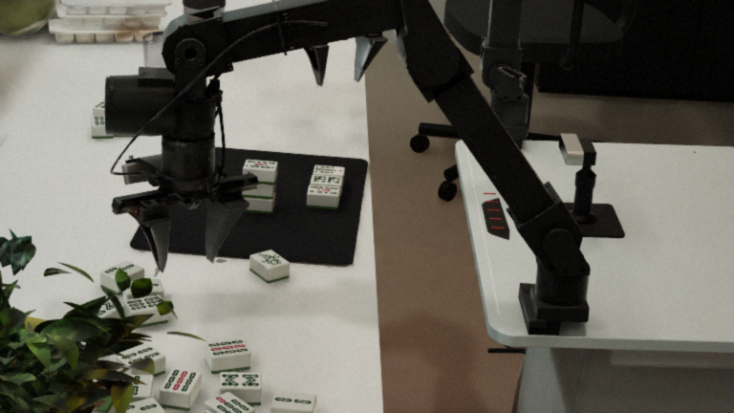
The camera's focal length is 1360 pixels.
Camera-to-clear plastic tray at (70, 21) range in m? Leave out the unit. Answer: 2.49
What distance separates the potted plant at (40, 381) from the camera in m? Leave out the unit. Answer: 1.10
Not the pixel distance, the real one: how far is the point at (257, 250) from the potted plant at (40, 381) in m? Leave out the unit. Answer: 0.66
